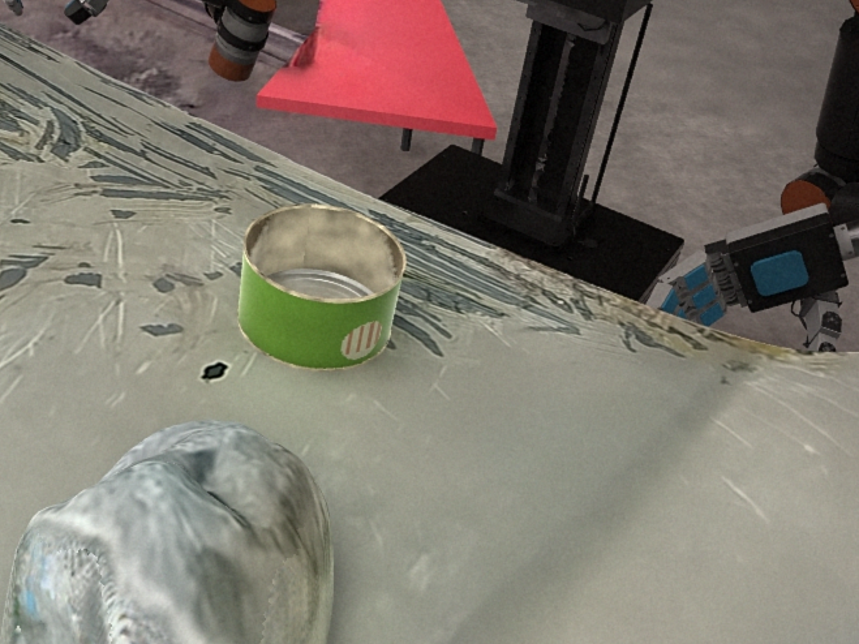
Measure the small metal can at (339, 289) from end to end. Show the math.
Real size ≈ 9.6 cm
Edge pixels: (241, 280), (398, 295)
Size in pixels = sqrt((398 - 241)^2 + (295 - 280)^2) = 158 px
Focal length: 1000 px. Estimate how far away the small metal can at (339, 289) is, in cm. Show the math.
Distance from the camera = focal length * real size / size in pixels = 1000 * 9.6 / 158 = 60.8 cm
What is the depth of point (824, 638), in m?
0.539
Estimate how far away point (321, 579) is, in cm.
46.1
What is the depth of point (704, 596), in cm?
53.9
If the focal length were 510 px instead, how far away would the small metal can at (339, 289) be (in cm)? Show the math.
Distance from the camera = focal length * real size / size in pixels = 510 * 9.6 / 158 = 31.0 cm
